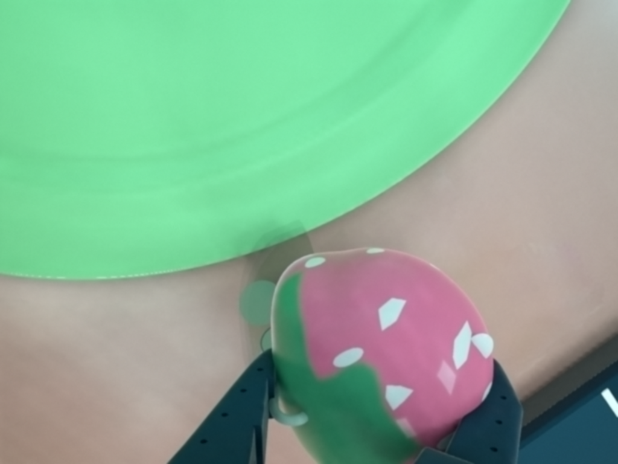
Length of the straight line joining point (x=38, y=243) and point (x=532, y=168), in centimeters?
16.3 centimeters.

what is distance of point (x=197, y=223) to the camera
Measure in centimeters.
18.3 centimeters.

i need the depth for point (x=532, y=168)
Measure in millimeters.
213 millimeters.

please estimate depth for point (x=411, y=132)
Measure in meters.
0.184 meters.

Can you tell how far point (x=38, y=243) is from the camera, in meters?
0.174 meters.

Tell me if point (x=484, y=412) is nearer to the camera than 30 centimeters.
Yes.

